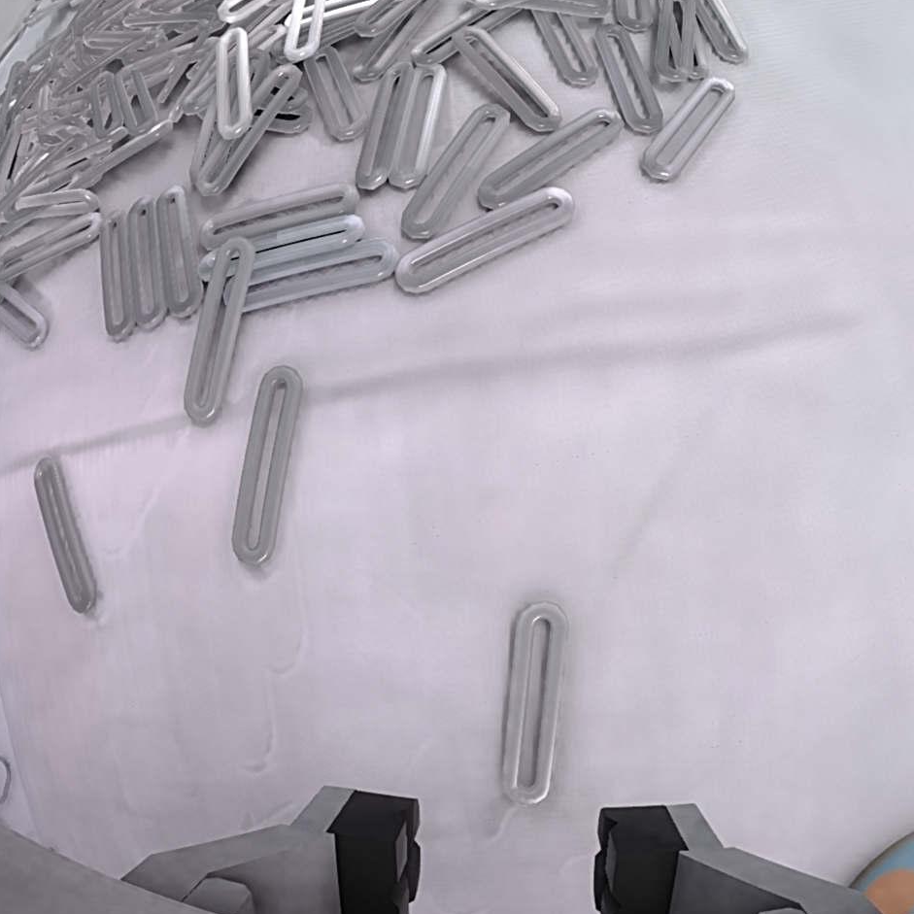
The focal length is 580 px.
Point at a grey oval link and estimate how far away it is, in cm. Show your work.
Position in the image: (546, 768)
Opposite edges: (509, 700), (561, 705)
Apparent span = sqrt((561 - 509)**2 + (705 - 700)**2) = 52 px
Physical span ~ 1.4 cm
Distance = focal length * physical span / apparent span = 580 * 1.4 / 52 = 15.6 cm
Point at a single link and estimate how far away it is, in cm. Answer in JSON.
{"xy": [428, 184], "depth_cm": 16.3}
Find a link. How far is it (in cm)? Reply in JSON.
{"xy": [36, 318], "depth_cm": 15.9}
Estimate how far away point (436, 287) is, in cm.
16.4
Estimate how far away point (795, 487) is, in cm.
15.9
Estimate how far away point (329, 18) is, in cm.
16.0
